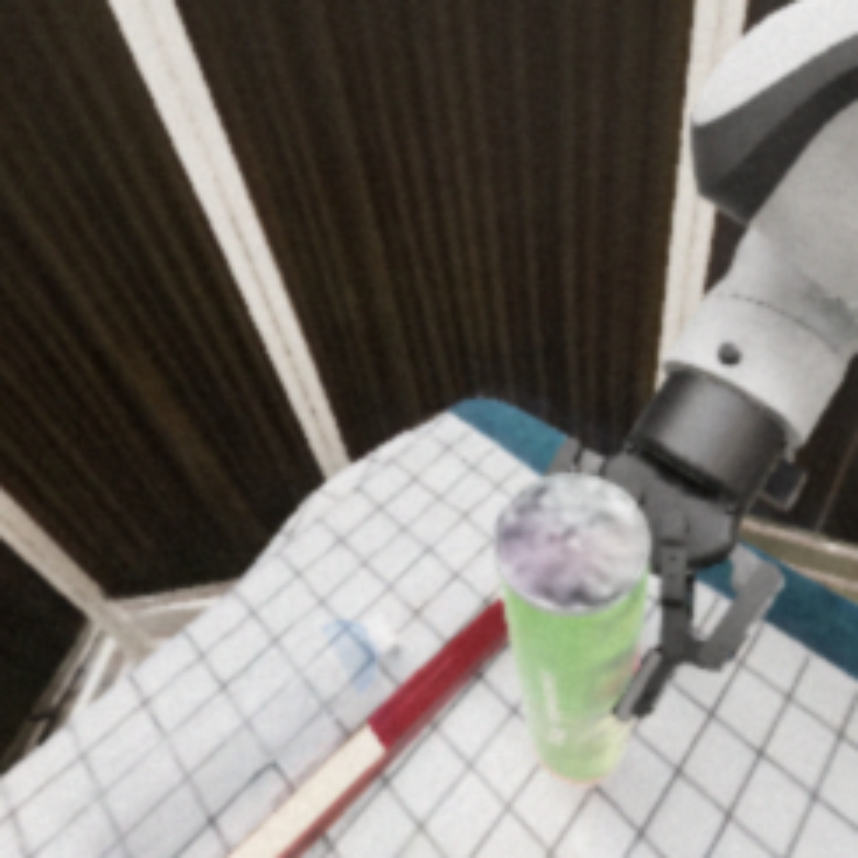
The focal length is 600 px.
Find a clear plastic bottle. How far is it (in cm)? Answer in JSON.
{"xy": [218, 751], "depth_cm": 40.4}
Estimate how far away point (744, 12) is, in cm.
68.5
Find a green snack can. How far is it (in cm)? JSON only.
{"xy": [597, 667], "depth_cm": 26.2}
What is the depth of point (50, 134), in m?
0.640
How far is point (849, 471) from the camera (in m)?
1.049
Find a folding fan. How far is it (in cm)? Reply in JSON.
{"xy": [299, 831], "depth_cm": 39.5}
